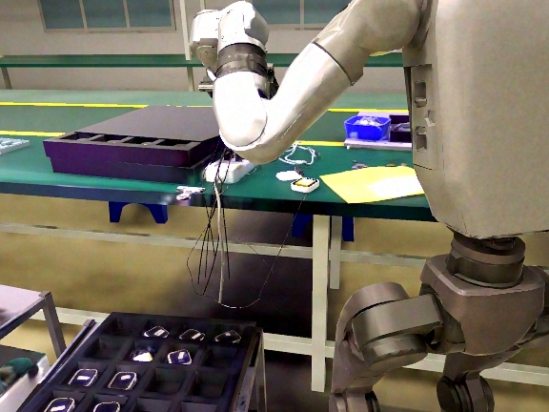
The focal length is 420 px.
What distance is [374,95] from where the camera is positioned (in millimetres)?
1739

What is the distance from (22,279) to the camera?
76.63 inches

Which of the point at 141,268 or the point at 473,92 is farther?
the point at 141,268

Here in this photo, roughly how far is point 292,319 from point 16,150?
1.072 meters

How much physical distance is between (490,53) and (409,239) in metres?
1.871

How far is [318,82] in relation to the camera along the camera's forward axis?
1.464 feet

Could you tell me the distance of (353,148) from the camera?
1021 mm

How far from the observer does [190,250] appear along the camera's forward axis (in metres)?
2.156

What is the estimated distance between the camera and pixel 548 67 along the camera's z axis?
1.391 feet

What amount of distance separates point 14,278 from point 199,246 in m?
0.870

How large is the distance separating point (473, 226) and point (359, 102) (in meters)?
1.207

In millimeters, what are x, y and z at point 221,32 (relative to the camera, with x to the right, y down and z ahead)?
(-63, -207, 509)

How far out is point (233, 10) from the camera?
51.0cm

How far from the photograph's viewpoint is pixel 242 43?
0.496 meters

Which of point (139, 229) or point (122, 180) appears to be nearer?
point (122, 180)

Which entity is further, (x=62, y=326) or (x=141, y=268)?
(x=141, y=268)

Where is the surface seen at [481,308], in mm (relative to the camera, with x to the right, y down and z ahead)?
(253, 125, 511)
